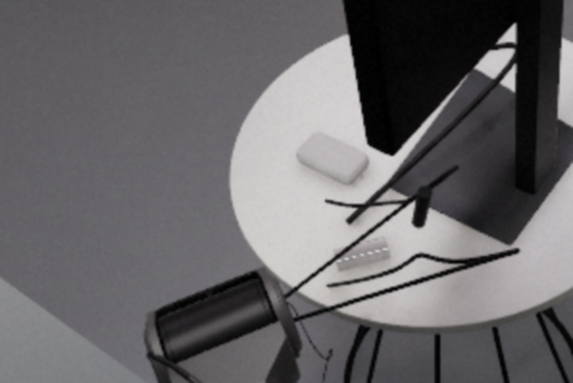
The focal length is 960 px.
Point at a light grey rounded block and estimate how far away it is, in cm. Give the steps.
Pixel: (350, 164)
Edge pixels: (303, 143), (362, 173)
Apparent span = √((362 − 303)² + (173 − 143)²) = 66 px
Real span ≈ 9.8 cm
Depth = focal length × real span ÷ apparent span = 960 × 9.8 ÷ 66 = 142.5 cm
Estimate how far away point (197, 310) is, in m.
0.649
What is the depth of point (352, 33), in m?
0.869
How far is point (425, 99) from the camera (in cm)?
97.4
